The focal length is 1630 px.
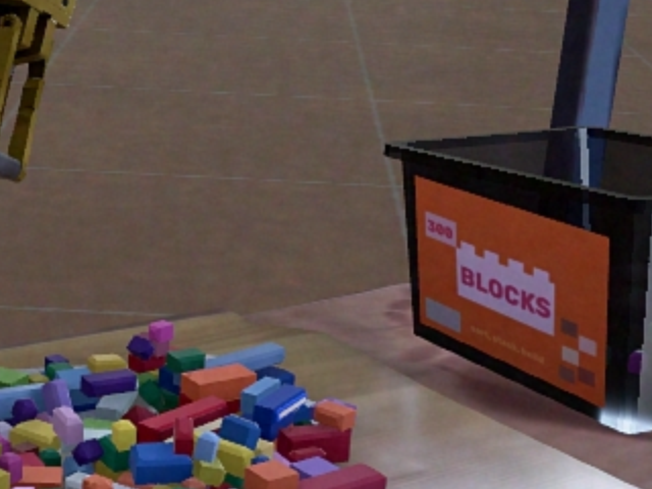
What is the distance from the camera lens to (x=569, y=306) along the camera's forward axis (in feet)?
2.743

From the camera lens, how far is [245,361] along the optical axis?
31.35 inches

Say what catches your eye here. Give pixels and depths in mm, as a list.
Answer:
- blue brick (151, 467): 682 mm
- black plastic tub (571, 253): 828 mm

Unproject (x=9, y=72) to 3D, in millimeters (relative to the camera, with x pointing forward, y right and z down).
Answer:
(707, -138, -75)

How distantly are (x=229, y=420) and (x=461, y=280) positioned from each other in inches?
9.09

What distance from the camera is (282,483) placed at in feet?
2.218

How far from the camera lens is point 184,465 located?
2.251 ft

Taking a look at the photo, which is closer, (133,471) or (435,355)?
(133,471)

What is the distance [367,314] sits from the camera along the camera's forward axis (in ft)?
3.215

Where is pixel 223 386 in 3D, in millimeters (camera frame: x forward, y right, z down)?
(757, -48, 66)

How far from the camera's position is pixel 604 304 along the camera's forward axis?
81.6 centimetres

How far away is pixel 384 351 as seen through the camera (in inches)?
36.19

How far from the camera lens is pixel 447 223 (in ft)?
2.963

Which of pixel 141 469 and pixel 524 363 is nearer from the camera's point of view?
pixel 141 469

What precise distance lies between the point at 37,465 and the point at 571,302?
0.292 meters

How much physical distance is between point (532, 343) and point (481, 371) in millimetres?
46

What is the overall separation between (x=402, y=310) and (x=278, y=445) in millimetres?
270
